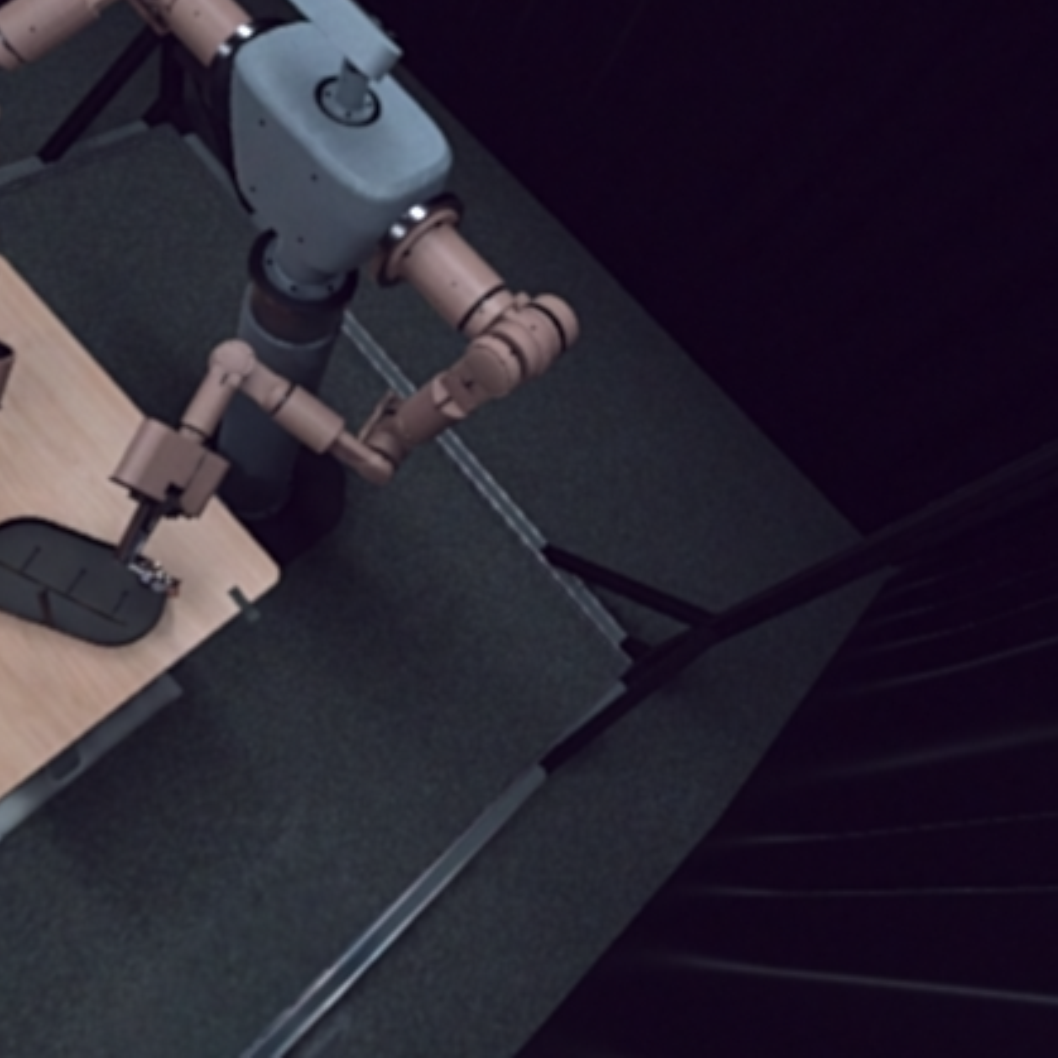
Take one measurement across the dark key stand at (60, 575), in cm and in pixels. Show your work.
Physical span: about 16.4 cm
Endpoints: (41, 626), (77, 530)
Apparent span = sqrt((77 - 41)^2 + (626 - 530)^2) = 103 px
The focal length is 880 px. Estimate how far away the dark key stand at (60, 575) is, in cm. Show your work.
Distance = focal length * physical span / apparent span = 880 * 16.4 / 103 = 140.1 cm
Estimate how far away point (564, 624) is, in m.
2.388
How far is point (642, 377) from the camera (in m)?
2.883
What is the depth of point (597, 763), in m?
2.247
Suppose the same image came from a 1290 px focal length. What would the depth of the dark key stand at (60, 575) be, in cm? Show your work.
Distance = focal length * physical span / apparent span = 1290 * 16.4 / 103 = 205.4 cm
